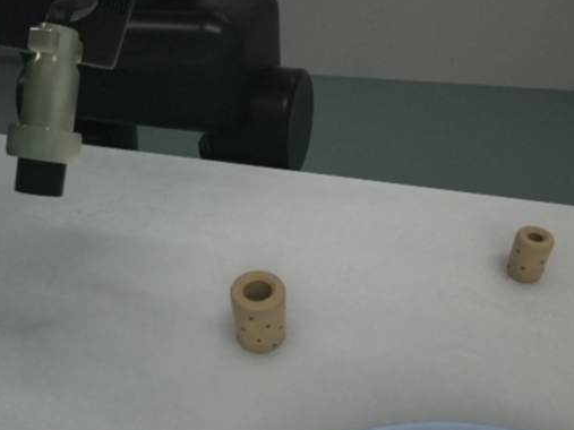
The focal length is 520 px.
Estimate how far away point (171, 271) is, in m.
0.299
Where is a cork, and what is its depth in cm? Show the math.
Location: (259, 298)
Edge pixels: (258, 270), (258, 354)
Span in the image = 354 - 270 = 84 px
Real span: about 3.9 cm
Distance = focal length * real span / span in the image = 520 * 3.9 / 84 = 24.1 cm
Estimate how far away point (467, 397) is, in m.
0.220
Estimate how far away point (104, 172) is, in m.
0.392
